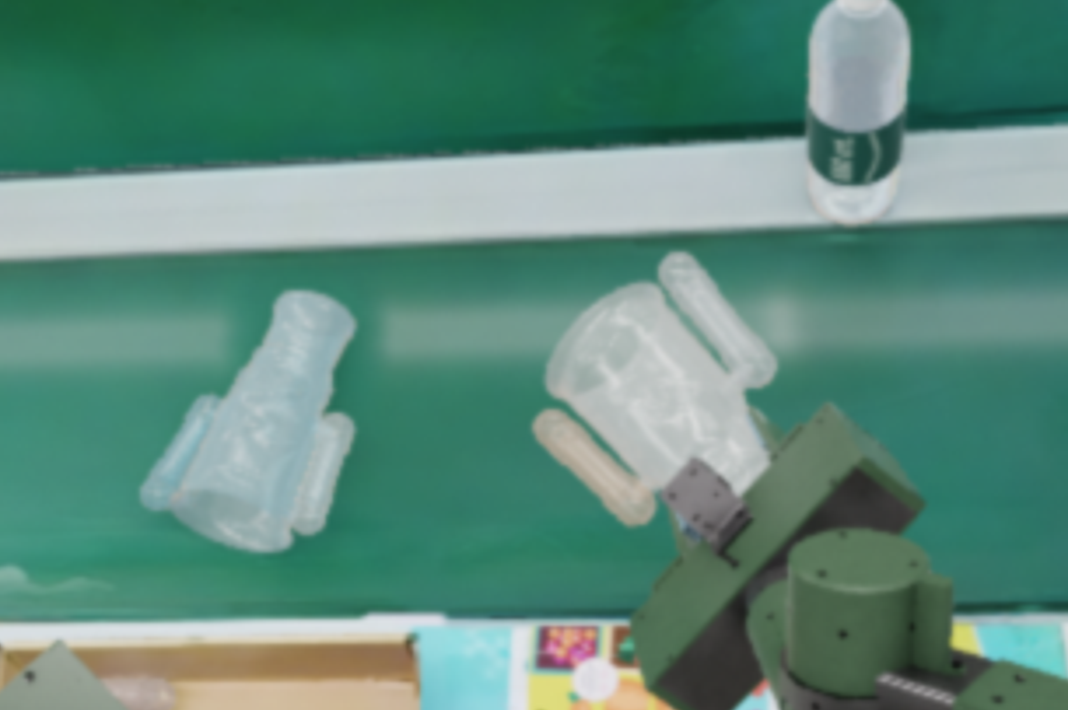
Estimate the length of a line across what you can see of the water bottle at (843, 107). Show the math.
Actual span ≈ 6.4 cm
Edge pixels: (808, 106), (906, 110)
Span in pixels = √((906 − 808)² + (110 − 106)²) = 98 px
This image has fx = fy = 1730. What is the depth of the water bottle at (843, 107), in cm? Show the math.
Depth = focal length × actual span ÷ span in pixels = 1730 × 6.4 ÷ 98 = 113.0 cm
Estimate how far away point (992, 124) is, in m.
1.302
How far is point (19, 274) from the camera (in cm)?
135.0
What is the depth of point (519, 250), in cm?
129.6
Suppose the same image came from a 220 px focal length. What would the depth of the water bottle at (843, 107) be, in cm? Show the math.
Depth = focal length × actual span ÷ span in pixels = 220 × 6.4 ÷ 98 = 14.4 cm
